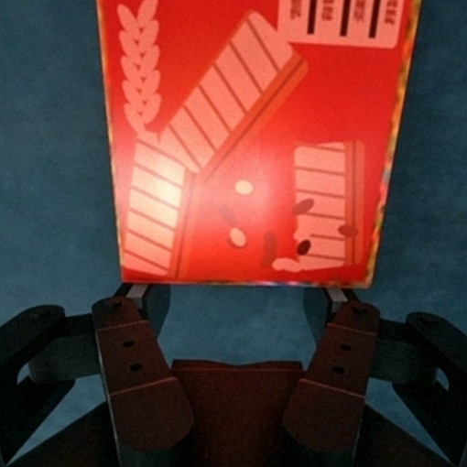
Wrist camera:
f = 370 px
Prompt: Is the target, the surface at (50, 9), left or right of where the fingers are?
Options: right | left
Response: left

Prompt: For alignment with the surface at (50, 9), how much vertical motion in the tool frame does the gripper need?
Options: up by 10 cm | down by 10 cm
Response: up by 10 cm

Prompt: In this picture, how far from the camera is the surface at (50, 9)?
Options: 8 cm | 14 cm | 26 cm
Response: 14 cm

